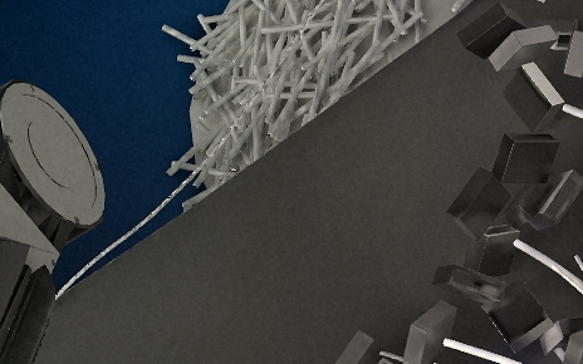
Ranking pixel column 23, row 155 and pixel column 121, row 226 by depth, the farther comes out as pixel column 121, row 226.
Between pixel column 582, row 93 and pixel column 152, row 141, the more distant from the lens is pixel column 152, row 141.
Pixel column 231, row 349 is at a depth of 1.32 meters.
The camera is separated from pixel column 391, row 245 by 1.35 meters.
